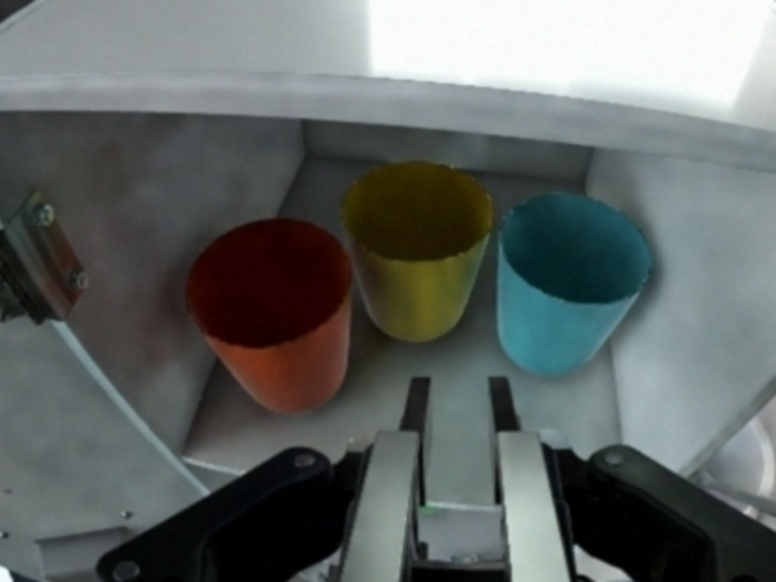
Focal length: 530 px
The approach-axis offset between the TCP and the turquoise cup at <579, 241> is 15.0 centimeters.
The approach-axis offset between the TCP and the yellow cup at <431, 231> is 17.3 centimeters.
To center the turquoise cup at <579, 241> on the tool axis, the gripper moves 6.8 centimeters right and 1.7 centimeters up.
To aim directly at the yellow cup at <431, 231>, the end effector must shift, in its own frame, up.
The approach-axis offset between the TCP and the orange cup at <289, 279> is 12.2 centimeters.
